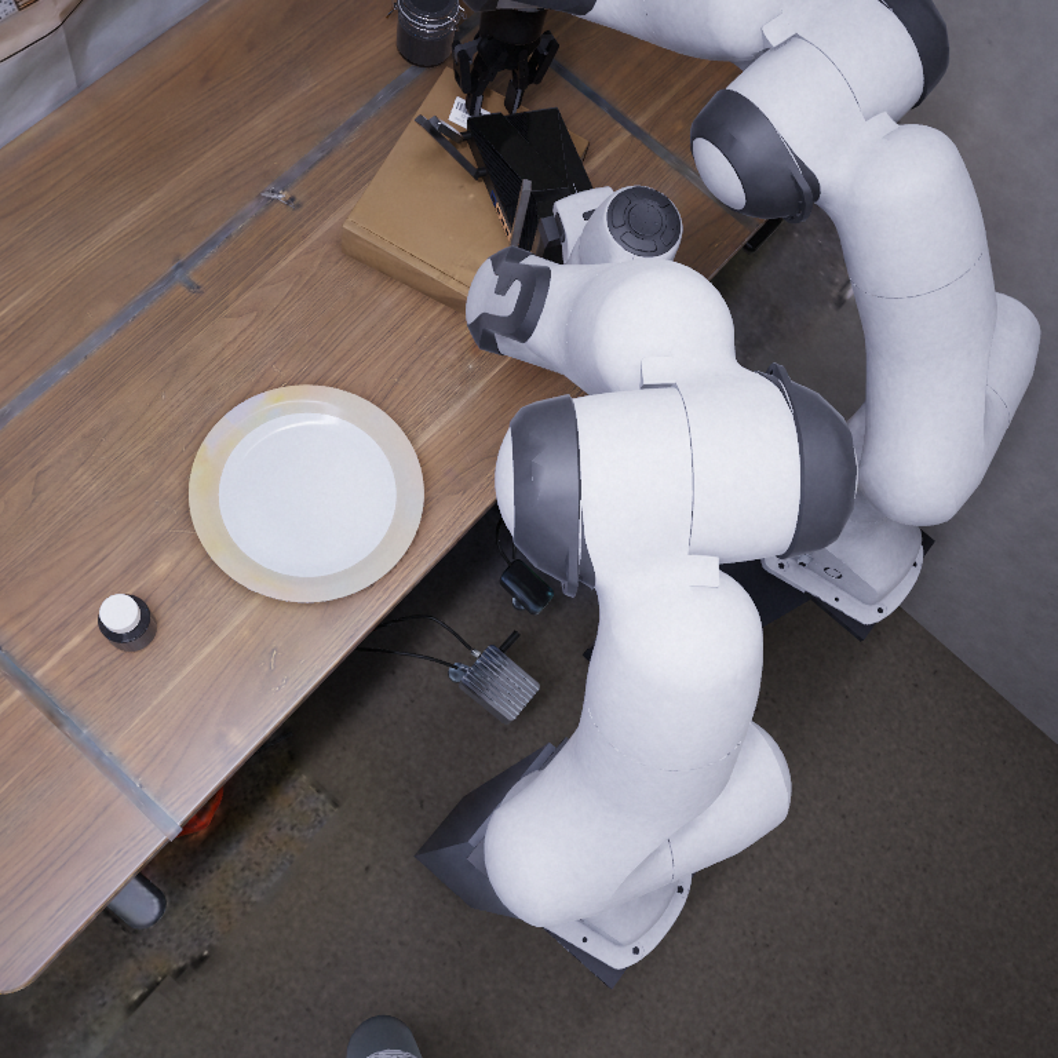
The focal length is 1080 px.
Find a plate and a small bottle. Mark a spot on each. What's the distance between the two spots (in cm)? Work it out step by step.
Plate: at (280, 502), depth ≈ 123.1 cm
Small bottle: at (139, 641), depth ≈ 112.5 cm
Offset in the image plane ≈ 19.2 cm
Depth offset = 123.1 − 112.5 = 10.6 cm
Straight-line distance = √(offset in the image plane² + depth offset²) = √(19.2² + 10.6²) = 21.9 cm
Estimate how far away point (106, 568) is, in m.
1.178
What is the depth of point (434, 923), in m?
1.943
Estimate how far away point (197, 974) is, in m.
1.853
